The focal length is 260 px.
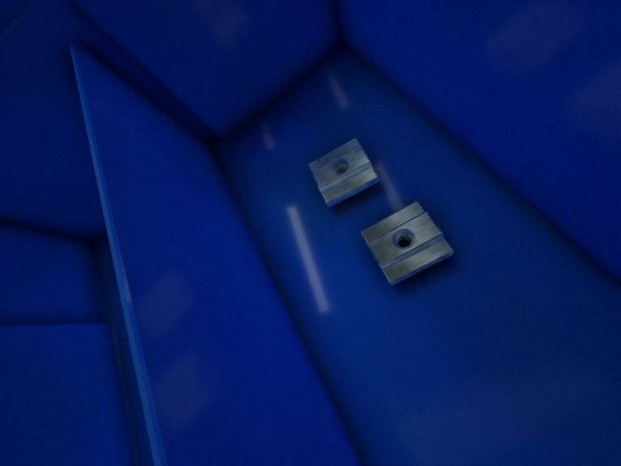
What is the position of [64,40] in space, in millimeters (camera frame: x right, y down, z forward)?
(-73, -57, 77)

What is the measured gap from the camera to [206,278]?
62mm

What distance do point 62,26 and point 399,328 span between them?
0.131m

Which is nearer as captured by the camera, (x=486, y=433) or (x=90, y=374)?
(x=486, y=433)

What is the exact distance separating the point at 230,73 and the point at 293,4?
3.4cm

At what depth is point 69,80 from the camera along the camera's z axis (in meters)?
0.085

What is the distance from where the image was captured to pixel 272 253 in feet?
0.329

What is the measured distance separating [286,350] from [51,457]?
0.259 ft

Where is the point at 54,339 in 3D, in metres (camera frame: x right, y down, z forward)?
(-0.094, 0.039, 0.097)

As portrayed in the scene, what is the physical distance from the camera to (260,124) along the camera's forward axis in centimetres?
12.1

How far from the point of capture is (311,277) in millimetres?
92

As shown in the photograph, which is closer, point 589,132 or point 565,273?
point 589,132

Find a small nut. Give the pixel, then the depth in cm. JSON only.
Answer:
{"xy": [386, 233], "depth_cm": 7.7}

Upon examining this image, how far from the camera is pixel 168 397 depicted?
0.037 metres

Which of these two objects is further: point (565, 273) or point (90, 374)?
point (90, 374)

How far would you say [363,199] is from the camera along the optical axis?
0.094 meters

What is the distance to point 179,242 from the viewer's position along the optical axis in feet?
0.203

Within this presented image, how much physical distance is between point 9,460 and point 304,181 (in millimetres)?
120
